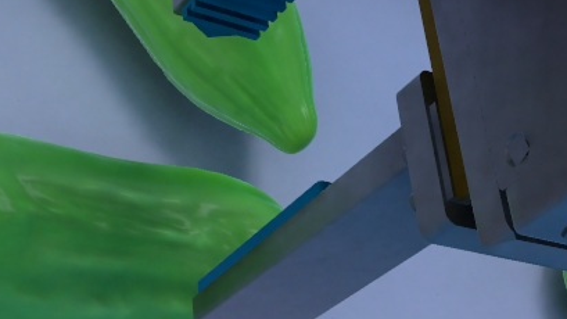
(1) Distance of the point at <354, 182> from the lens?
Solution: Close to 8.0 inches.
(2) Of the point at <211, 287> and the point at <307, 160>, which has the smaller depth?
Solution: Closer: the point at <211, 287>
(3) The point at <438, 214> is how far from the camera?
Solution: 6.7 inches from the camera.
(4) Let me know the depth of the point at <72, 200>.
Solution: Around 10.6 inches.
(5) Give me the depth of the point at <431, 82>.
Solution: The point at <431, 82> sits about 7.2 inches away.
